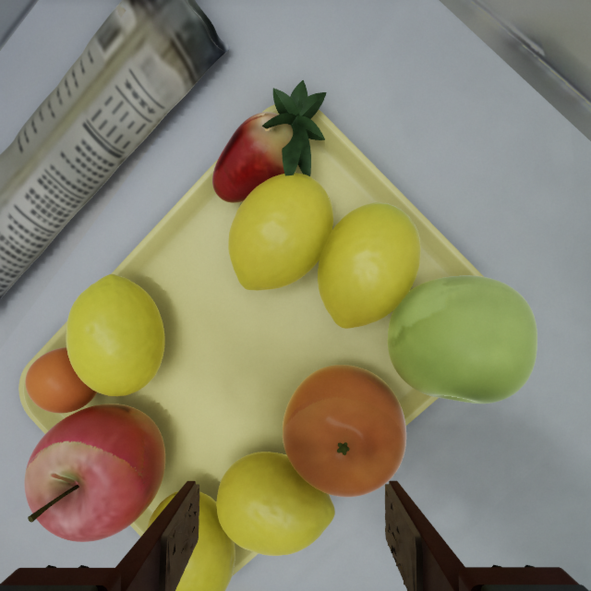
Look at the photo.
Input: Is the orange seen at 326,440 in excess of 19in from the lens? True or false?
Output: False
Input: Is the green fruit seen at 472,360 in excess of 4in from the lens? True or false?
Output: True
Input: Is the yellow lemon seen at 385,238 in excess of 10in from the lens? True or false?
Output: False
Input: Is pixel 302,525 in excess of 20in from the lens? True or false?
Output: False
Input: Is pixel 451,387 in excess of 10in from the lens? True or false?
Output: False
Input: Is pixel 452,573 in excess of 8in from the lens? True or false?
Output: False
Input: Given 20in, is the red apple seen at 109,460 nearer the camera than that? True or false?
Output: True
